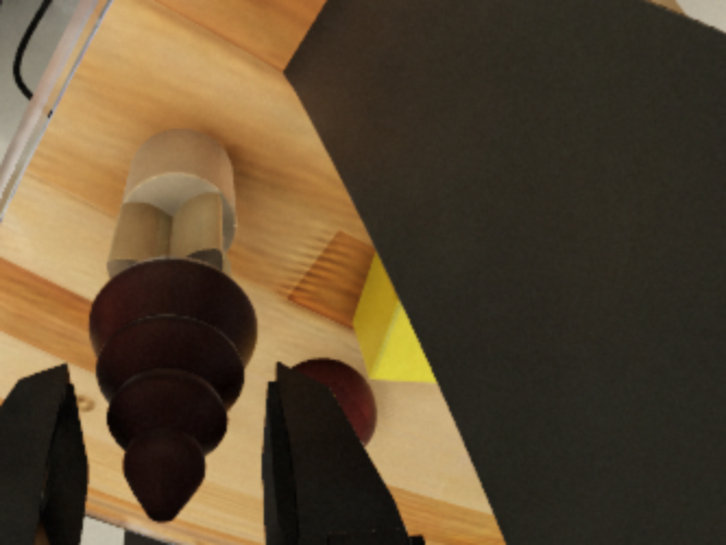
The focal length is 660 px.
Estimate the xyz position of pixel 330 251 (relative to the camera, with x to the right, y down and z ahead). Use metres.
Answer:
(-0.010, -0.006, 0.201)

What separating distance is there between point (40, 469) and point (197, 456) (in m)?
0.024

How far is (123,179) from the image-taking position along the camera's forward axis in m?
0.174

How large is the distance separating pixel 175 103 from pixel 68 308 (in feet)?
0.254

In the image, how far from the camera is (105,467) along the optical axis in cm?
23.7

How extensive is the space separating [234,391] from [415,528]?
0.211m

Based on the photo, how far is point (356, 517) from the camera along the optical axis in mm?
91

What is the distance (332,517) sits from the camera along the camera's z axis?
3.57 inches

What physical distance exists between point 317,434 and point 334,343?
11.8 centimetres

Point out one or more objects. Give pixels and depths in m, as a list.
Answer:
- dark red cone (175, 341): 0.109 m

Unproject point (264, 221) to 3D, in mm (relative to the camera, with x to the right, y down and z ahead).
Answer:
(-29, -15, 190)

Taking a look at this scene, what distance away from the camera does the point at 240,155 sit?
0.177 meters

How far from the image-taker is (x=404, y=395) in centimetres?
24.3

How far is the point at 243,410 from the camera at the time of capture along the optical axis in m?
0.232

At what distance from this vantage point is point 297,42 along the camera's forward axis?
6.43 inches
